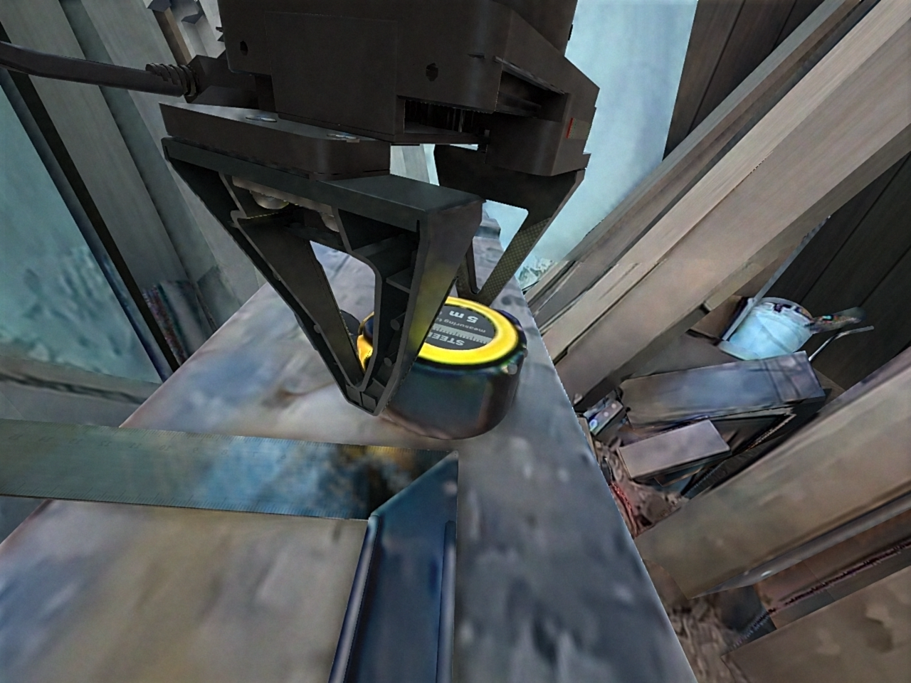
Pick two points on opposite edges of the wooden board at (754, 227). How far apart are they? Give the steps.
Actual size ≈ 17.3 cm
Edge pixels: (726, 197), (780, 254)
Size in pixels = sqrt((780 - 726)^2 + (254 - 197)^2) = 79 px
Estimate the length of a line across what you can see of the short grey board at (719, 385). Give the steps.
Actual size ≈ 12.6 cm
Edge pixels: (717, 365), (724, 414)
Size in pixels = sqrt((724 - 717)^2 + (414 - 365)^2) = 49 px
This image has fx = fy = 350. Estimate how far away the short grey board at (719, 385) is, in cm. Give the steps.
Distance from the camera = focal length * actual size / size in pixels = 350 * 12.6 / 49 = 90.0 cm
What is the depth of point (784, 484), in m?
0.599
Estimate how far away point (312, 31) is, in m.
0.062
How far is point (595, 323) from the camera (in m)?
0.930
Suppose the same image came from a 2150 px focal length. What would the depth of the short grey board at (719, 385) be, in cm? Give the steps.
Distance from the camera = focal length * actual size / size in pixels = 2150 * 12.6 / 49 = 552.9 cm
